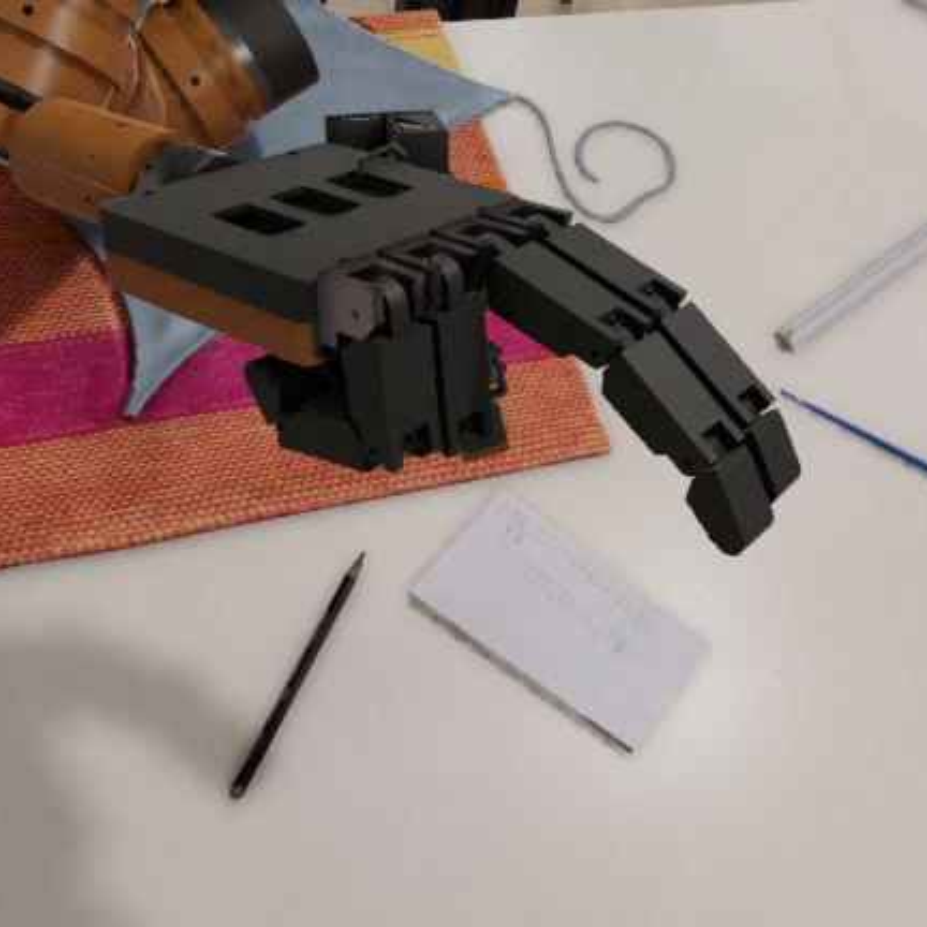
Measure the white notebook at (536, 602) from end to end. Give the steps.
True size ≈ 17.7 cm
Edges: (455, 542), (669, 700)
Size in pixels = √((669 − 455)² + (700 − 542)²) = 266 px
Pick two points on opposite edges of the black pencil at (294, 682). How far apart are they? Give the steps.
True size ≈ 17.7 cm
Edges: (233, 798), (364, 551)
Size in pixels = √((364 − 233)² + (798 − 551)²) = 280 px
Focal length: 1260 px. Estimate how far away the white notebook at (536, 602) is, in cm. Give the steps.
Depth = focal length × true size / size in pixels = 1260 × 17.7 / 266 = 83.8 cm
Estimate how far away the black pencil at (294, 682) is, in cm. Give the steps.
Depth = focal length × true size / size in pixels = 1260 × 17.7 / 280 = 79.7 cm
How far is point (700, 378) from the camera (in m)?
0.470
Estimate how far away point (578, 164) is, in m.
1.058
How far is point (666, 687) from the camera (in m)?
0.833
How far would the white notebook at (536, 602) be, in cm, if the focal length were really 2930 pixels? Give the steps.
Depth = focal length × true size / size in pixels = 2930 × 17.7 / 266 = 195.0 cm
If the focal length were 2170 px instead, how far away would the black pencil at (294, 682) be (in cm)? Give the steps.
Depth = focal length × true size / size in pixels = 2170 × 17.7 / 280 = 137.2 cm
